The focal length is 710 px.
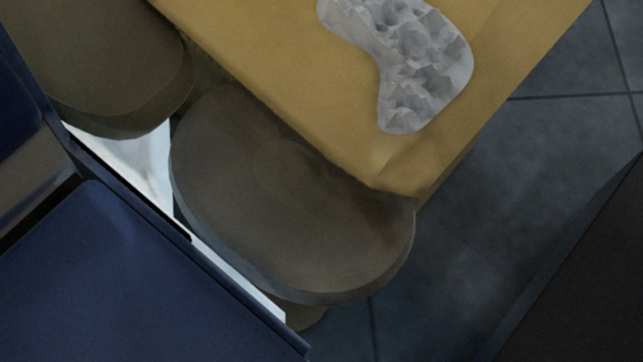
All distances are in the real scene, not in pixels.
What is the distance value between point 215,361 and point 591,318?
627mm

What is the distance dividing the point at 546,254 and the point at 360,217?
68.2 centimetres

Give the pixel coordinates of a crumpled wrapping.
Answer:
(429, 79)

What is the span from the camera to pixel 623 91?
1494 millimetres

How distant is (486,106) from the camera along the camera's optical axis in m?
0.781

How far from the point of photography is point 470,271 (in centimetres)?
131.9

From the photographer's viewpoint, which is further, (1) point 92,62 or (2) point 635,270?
(2) point 635,270

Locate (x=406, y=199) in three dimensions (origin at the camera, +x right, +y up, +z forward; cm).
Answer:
(9.7, -2.2, 80.8)

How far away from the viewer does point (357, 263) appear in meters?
0.768

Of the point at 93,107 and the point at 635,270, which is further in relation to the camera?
the point at 635,270

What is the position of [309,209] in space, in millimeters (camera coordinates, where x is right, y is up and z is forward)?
(-14, -31, 785)

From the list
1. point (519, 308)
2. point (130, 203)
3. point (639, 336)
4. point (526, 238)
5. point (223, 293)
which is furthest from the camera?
point (526, 238)

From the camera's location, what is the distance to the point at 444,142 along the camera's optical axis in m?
0.757

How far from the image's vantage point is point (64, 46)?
2.570ft

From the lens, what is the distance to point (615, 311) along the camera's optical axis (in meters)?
1.048

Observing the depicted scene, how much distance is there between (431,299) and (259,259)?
1.987 ft

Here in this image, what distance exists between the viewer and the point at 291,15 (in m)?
0.800

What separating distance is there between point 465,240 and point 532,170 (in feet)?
0.686
